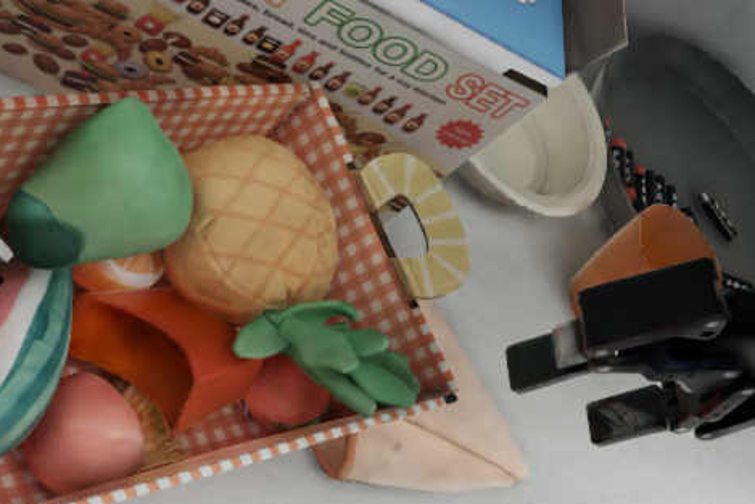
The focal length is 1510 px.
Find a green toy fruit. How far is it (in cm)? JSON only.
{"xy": [124, 160], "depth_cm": 65.3}
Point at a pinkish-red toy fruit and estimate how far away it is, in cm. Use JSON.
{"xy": [68, 435], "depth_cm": 64.8}
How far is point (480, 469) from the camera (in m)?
0.879
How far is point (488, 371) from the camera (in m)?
0.927
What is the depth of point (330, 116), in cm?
77.5
